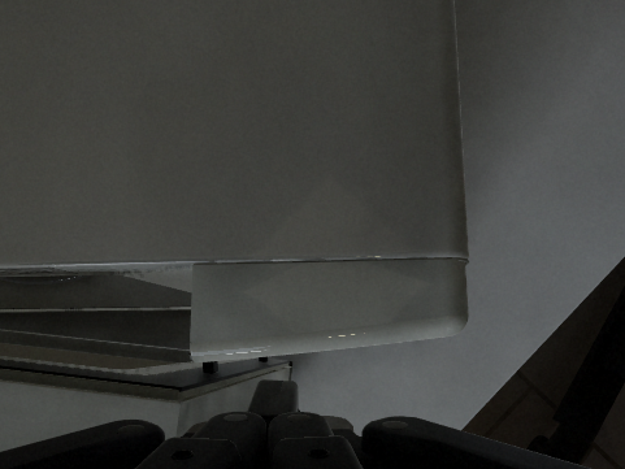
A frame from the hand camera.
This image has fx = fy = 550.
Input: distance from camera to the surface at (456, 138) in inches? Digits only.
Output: 8
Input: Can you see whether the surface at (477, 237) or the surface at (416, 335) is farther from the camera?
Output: surface at (477, 237)
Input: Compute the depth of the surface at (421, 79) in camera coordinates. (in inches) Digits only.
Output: 8
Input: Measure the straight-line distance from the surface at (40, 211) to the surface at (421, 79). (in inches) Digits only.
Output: 6
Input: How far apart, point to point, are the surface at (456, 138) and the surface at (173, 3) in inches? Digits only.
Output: 5
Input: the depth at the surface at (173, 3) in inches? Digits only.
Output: 9
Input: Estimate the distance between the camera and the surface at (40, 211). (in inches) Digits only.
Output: 8
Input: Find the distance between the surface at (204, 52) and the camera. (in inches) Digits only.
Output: 8
